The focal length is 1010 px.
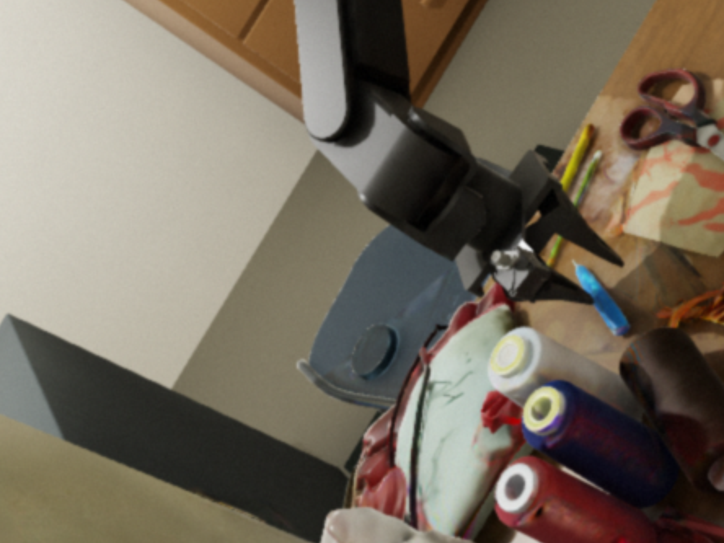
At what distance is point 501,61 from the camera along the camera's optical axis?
2512 millimetres

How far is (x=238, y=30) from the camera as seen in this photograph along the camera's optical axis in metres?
2.413

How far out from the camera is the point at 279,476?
1.835 meters

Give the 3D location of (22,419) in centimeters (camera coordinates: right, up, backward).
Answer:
(-50.0, -21.8, -150.0)

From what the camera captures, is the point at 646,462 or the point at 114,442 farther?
the point at 114,442

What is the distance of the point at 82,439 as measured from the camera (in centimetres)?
138.5

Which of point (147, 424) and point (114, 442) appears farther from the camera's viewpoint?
point (147, 424)

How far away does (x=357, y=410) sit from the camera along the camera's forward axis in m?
2.286

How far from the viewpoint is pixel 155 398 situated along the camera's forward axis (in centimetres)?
186.1

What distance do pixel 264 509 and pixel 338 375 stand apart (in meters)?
0.497

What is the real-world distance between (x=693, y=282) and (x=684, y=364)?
105 mm

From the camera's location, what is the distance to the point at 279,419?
2.523m

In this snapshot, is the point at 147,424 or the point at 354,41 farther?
the point at 147,424

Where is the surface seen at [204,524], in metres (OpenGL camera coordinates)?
(-0.197, -0.317, -1.274)

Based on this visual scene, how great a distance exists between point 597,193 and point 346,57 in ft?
0.871

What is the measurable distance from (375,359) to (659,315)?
42.6cm

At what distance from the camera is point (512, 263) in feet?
2.117
